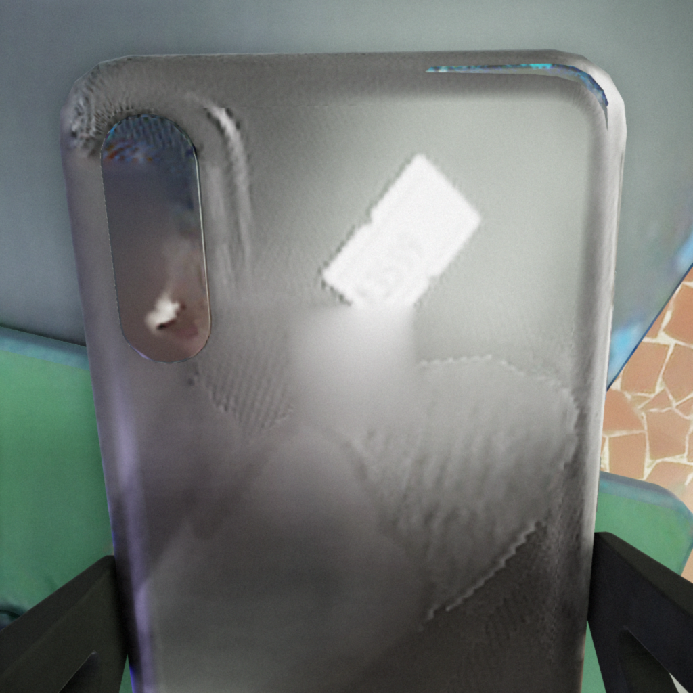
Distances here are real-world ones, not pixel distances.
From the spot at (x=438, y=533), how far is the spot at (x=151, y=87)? 7.4 centimetres
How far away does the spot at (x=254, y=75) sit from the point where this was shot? 8.2 centimetres
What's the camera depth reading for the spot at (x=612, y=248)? 9.0 centimetres
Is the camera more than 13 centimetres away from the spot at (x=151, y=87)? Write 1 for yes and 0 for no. 0
